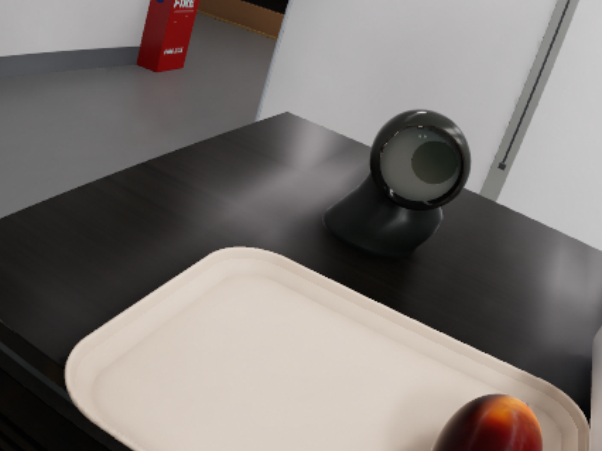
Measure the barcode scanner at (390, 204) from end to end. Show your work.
Actual span ~ 15.8 cm
Endpoints: (360, 251), (448, 119)
Apparent span = sqrt((448 - 360)**2 + (251 - 119)**2) = 159 px
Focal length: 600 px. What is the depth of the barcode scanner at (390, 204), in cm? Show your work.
Depth = focal length * actual span / apparent span = 600 * 15.8 / 159 = 59.6 cm
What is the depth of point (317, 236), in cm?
60.7
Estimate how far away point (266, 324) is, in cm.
44.9
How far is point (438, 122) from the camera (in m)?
0.544
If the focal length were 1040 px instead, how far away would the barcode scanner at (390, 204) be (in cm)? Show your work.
Depth = focal length * actual span / apparent span = 1040 * 15.8 / 159 = 103.3 cm
